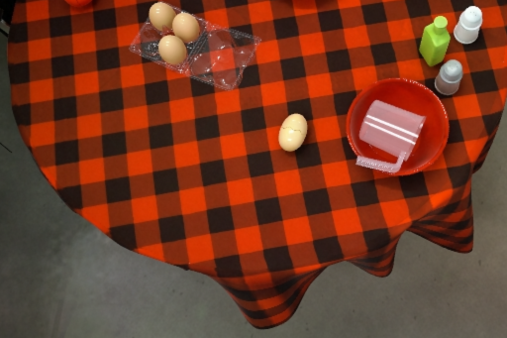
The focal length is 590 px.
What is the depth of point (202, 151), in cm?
99.6
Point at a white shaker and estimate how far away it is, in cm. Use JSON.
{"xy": [466, 32], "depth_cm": 100.4}
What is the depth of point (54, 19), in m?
1.074
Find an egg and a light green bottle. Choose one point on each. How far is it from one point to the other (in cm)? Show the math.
Egg: pixel (170, 45), depth ≈ 98.1 cm
Light green bottle: pixel (437, 50), depth ≈ 96.5 cm
Offset across the image ≈ 44.0 cm
Depth offset = 98.1 - 96.5 = 1.6 cm
Total distance = √(offset across the image² + depth offset²) = √(44.0² + 1.6²) = 44.0 cm
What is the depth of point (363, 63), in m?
1.033
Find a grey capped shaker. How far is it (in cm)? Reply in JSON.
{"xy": [448, 77], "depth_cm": 95.9}
